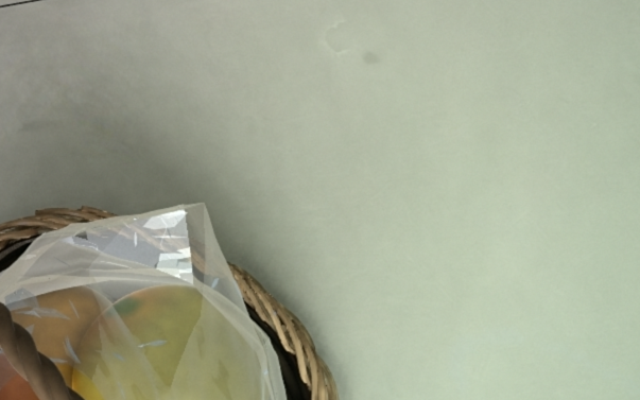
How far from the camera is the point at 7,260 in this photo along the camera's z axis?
1516 millimetres

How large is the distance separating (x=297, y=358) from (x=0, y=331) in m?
0.23

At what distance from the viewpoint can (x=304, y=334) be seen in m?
1.43

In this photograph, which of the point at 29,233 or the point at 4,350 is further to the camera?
the point at 29,233

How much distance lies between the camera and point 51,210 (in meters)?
1.43

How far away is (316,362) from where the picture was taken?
4.684 ft

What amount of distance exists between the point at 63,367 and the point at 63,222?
68mm

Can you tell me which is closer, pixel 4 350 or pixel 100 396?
pixel 4 350

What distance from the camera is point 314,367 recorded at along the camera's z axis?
142.4 centimetres

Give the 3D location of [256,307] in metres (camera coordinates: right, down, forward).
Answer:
(-0.029, 0.049, 1.427)

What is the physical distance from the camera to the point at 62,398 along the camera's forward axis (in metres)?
1.21

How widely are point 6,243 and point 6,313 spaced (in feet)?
0.64

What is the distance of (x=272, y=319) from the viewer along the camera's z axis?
1.43 meters

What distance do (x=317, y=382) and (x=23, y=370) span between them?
0.23 metres

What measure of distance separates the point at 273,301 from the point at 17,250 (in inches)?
6.03

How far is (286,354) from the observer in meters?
1.51

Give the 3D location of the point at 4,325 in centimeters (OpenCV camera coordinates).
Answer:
(-12.5, 5.0, 123.5)

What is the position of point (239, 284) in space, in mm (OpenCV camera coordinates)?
(-37, 39, 1427)

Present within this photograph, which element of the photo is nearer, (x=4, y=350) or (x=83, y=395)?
(x=4, y=350)

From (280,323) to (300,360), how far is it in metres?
0.02

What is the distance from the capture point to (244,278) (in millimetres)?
1432
